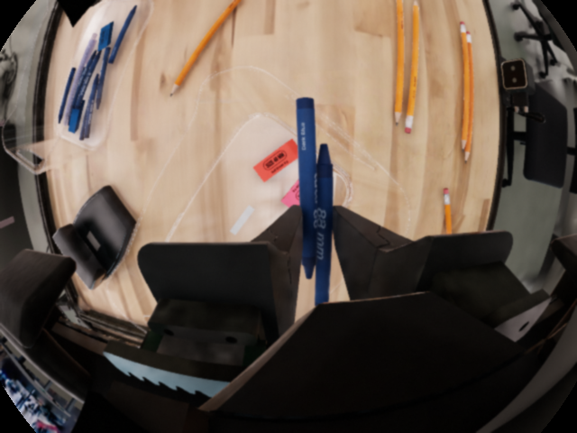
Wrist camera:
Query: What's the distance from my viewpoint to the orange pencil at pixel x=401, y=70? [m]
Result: 0.191
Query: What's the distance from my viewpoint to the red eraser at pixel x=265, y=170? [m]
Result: 0.225
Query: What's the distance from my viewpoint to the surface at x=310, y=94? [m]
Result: 0.211
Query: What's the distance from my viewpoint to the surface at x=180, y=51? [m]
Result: 0.193
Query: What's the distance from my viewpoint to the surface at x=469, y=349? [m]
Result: 0.016
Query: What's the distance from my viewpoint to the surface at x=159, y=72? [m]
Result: 0.200
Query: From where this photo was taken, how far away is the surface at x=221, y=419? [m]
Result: 0.013
